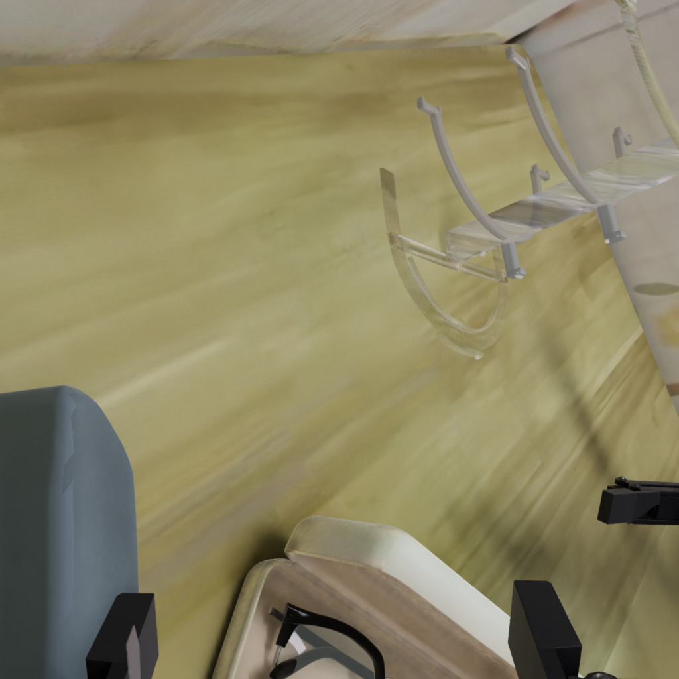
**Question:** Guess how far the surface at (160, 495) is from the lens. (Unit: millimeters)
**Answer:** 306 mm.

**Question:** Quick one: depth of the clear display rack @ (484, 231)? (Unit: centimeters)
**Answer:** 50.1 cm.

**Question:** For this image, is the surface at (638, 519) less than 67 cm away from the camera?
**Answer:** Yes.

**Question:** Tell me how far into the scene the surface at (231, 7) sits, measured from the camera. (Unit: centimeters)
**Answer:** 36.5 cm.

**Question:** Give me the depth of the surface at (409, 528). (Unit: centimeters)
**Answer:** 41.7 cm.

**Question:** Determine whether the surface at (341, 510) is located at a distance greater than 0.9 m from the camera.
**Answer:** No.

